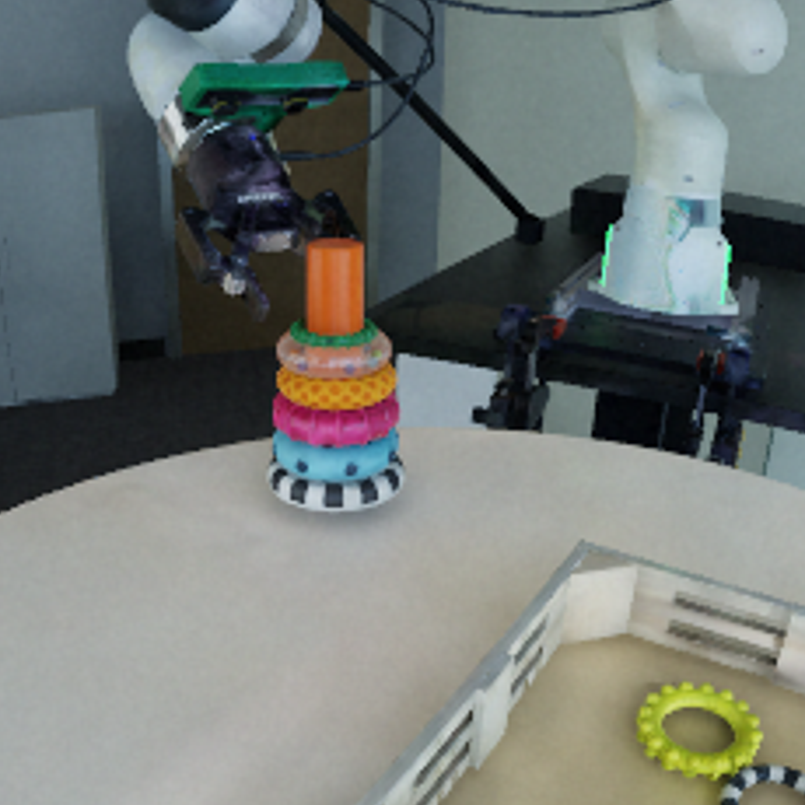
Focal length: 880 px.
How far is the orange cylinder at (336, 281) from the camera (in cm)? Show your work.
Physical span ≈ 6.8 cm
Opposite edges: (336, 238), (336, 336)
Span in the image = 336 - 238 = 98 px
Depth = focal length × physical span / span in the image = 880 × 6.8 / 98 = 61.1 cm
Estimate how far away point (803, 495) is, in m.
0.698
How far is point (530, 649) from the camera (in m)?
0.459
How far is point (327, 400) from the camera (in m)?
0.614
